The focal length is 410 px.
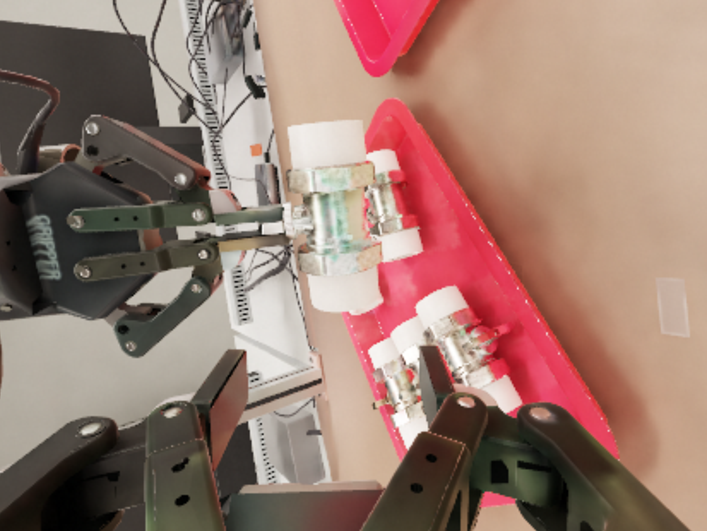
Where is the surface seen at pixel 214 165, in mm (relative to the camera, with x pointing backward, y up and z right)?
(-1073, 274, -358)

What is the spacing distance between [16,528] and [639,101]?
0.951 ft

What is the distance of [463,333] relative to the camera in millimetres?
321

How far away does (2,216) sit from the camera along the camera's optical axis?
0.644 feet

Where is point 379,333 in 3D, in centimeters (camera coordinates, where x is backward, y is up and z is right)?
(-49.2, -7.6, 3.4)

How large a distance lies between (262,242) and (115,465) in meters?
0.13

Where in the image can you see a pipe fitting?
[326,208]

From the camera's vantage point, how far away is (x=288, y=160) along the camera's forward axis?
2.193ft

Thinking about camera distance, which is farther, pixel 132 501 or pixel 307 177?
pixel 307 177

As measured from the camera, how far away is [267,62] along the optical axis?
2.213 ft

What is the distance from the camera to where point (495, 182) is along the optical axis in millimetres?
304

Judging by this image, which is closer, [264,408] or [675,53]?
[675,53]

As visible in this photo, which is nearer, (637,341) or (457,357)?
(637,341)

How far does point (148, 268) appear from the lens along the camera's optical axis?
0.21m

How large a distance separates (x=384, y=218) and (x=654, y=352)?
225mm

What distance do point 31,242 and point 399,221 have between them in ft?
0.84

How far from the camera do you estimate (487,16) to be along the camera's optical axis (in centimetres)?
28.0

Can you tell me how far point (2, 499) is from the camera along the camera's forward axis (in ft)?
0.29
